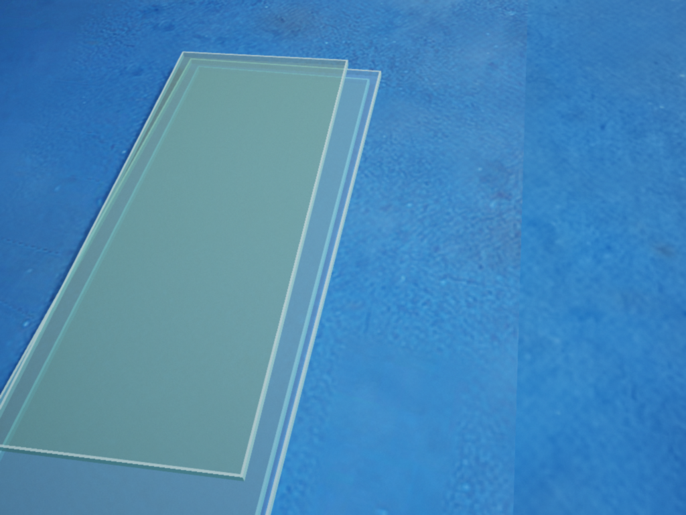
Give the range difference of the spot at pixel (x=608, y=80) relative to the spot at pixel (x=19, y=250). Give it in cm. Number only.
7.6

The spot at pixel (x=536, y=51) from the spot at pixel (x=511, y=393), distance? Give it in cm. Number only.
29.5

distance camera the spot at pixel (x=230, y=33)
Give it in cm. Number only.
55.1

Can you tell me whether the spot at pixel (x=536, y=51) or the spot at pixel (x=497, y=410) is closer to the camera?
spot at pixel (x=497, y=410)

